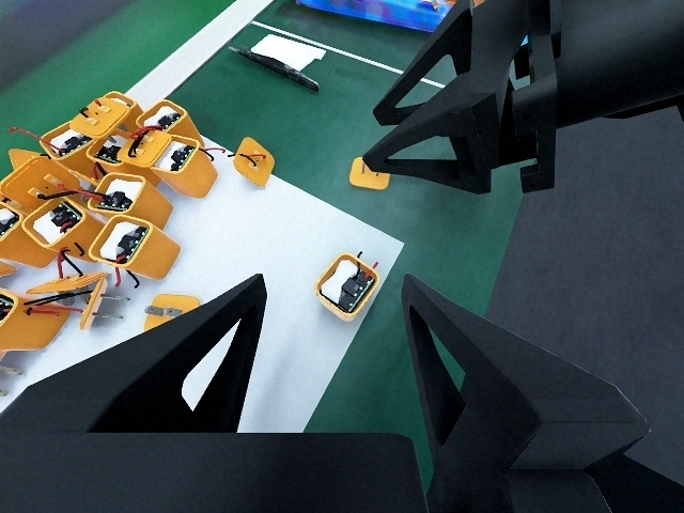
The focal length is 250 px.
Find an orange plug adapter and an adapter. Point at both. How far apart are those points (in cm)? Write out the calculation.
Orange plug adapter: at (343, 291), depth ~ 15.7 cm
Adapter: at (51, 219), depth ~ 17.2 cm
Difference in the image plane ~ 20.2 cm
Depth difference = 17.2 - 15.7 = 1.5 cm
Total distance = sqrt(difference in the image plane**2 + depth difference**2) = sqrt(20.2**2 + 1.5**2) = 20.3 cm
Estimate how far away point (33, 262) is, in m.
0.184
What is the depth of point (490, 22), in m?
0.119
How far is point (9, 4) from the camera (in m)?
0.347
